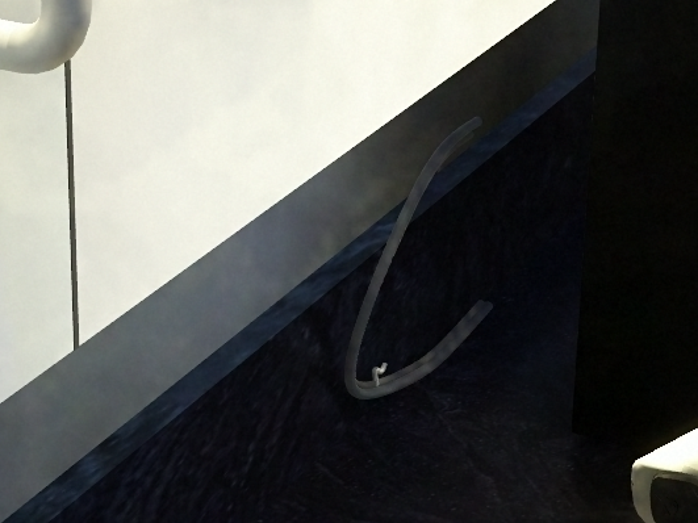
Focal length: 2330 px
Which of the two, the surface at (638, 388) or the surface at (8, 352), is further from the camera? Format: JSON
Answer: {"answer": "surface at (638, 388)"}
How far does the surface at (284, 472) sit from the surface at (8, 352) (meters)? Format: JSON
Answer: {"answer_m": 0.89}
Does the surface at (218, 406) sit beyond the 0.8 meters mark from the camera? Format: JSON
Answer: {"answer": true}
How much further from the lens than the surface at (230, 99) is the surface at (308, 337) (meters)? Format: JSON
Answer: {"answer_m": 0.81}
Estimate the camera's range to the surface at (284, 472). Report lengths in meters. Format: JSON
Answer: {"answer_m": 1.32}
